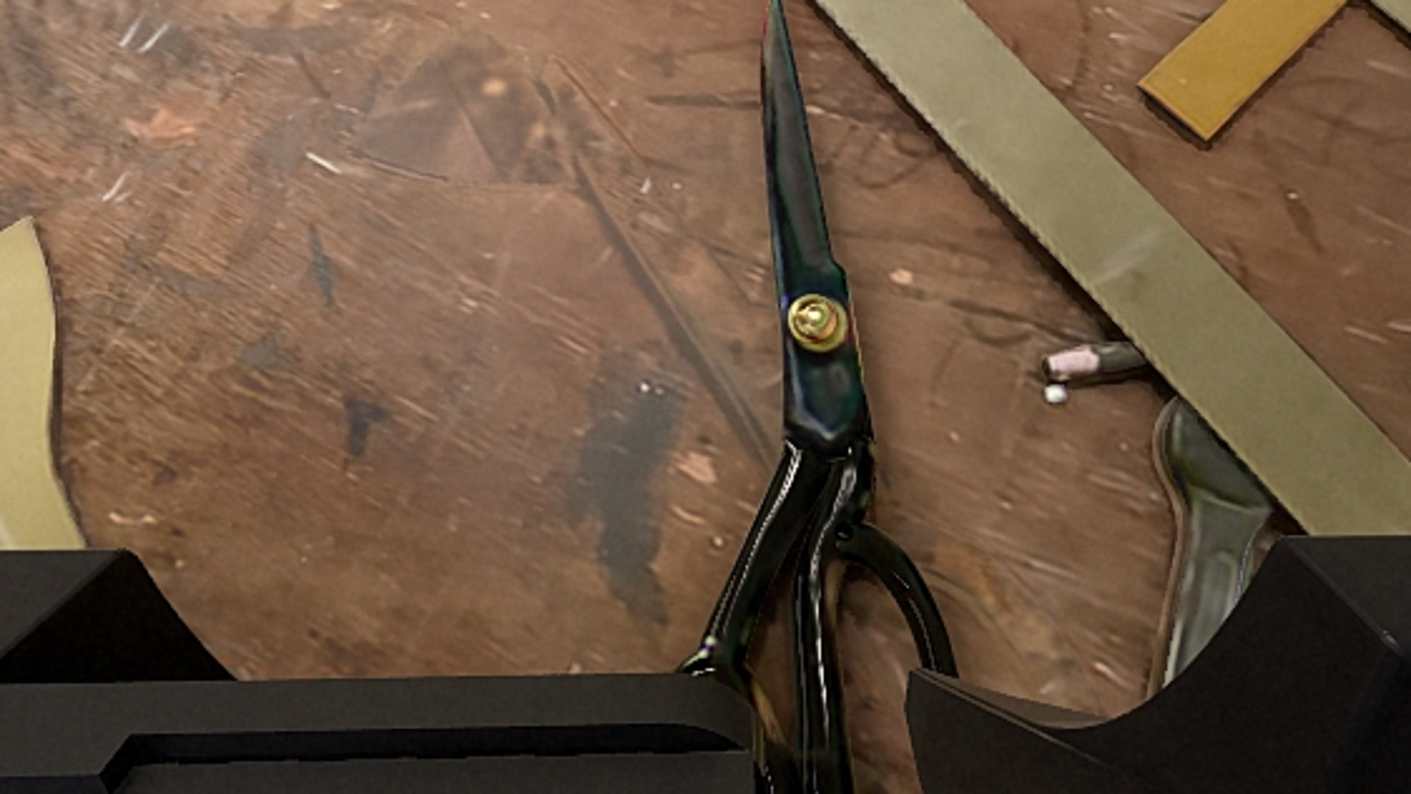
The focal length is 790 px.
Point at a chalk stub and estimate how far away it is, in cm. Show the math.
Location: (1093, 365)
Edge pixels: (1042, 368), (1138, 351)
Span in pixels = √((1138 - 1042)² + (368 - 351)²) = 97 px
Actual span ≈ 2.8 cm
Depth = focal length · actual span / span in pixels = 790 · 2.8 / 97 = 22.8 cm
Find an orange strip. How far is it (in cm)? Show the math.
Location: (1223, 71)
Edge pixels: (1216, 10), (1276, 70)
Span in pixels = √((1276 - 1216)² + (70 - 10)²) = 85 px
Actual span ≈ 2.9 cm
Depth = focal length · actual span / span in pixels = 790 · 2.9 / 85 = 27.0 cm
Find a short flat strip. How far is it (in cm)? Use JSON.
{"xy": [1249, 413], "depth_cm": 22.1}
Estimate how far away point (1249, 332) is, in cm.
22.9
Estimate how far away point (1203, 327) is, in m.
0.228
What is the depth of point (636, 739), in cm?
3.8
